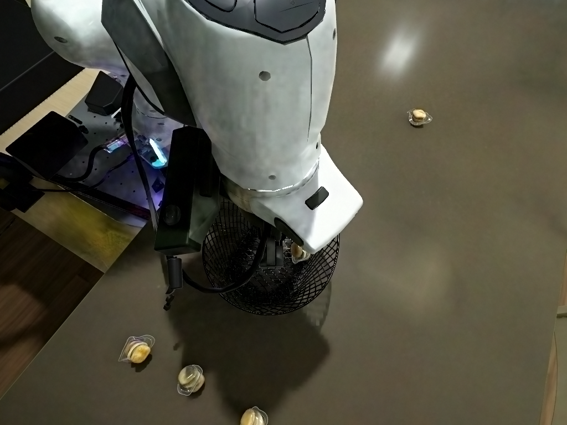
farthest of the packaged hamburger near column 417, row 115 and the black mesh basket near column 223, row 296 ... The packaged hamburger.
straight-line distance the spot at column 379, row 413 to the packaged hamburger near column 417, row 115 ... 518 millimetres.
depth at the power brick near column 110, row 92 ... 808 millimetres.
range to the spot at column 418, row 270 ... 499 millimetres.
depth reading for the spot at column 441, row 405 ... 419 millimetres.
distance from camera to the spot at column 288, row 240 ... 509 millimetres.
